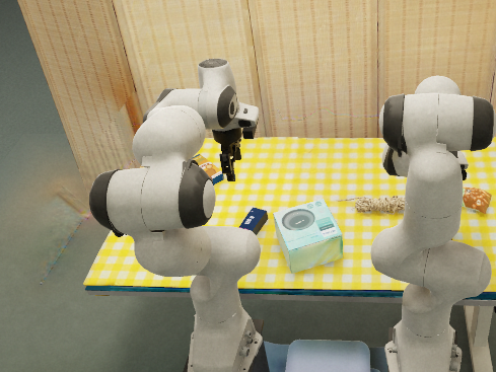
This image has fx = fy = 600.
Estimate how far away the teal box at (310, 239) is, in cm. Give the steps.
Physical span ≈ 18.8 cm
Edges: (300, 204), (318, 265)
Span in the image = sqrt((318 - 300)^2 + (265 - 204)^2) = 64 px
Distance = focal length * physical span / span in the image = 600 * 18.8 / 64 = 176.2 cm
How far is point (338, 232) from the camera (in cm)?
170.6
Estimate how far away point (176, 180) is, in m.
1.026
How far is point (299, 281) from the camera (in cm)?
170.0
